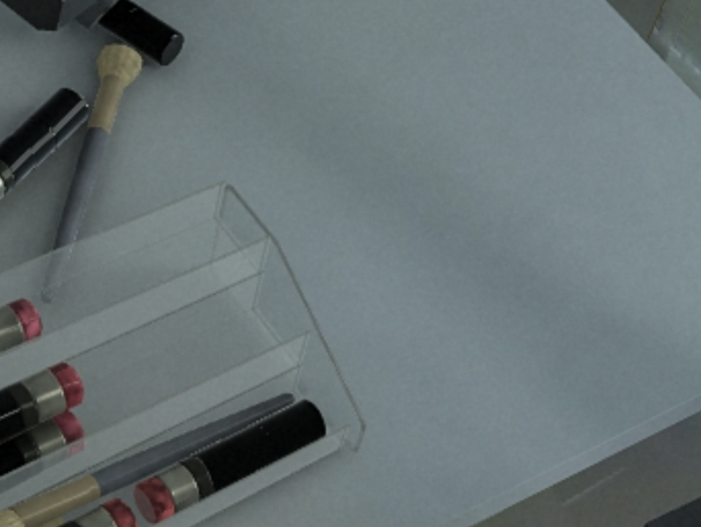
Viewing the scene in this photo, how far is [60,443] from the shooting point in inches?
26.89

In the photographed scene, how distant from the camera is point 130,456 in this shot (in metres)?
0.705

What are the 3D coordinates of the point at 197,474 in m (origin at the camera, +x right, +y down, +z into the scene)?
(-0.059, 0.081, 0.701)

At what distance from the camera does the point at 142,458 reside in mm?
704

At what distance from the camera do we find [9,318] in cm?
68.3

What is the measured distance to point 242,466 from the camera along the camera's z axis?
0.711 m

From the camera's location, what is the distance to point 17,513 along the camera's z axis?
2.204 feet

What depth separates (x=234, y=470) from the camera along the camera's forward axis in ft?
2.326

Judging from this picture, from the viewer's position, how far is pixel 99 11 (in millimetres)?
832

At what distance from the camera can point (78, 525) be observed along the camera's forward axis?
678 mm
